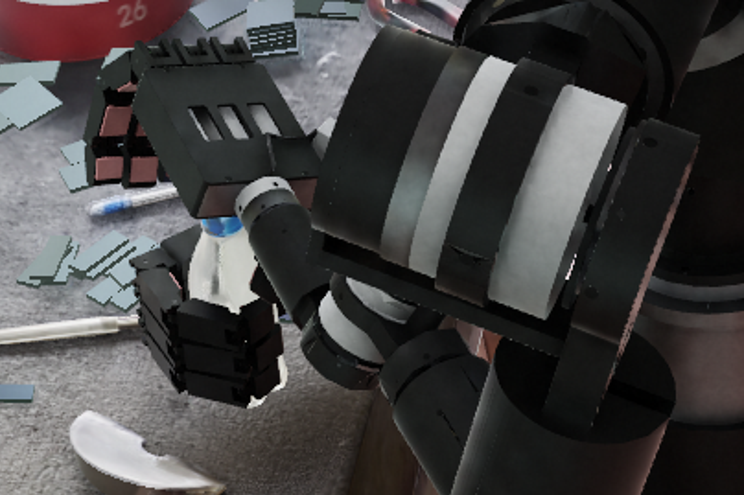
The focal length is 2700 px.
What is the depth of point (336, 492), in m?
2.325
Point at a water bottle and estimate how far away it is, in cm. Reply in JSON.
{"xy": [225, 278], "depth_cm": 224.0}
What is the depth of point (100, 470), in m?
2.334
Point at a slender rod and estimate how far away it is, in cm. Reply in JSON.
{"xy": [105, 324], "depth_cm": 251.7}
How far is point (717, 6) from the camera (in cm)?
167.2
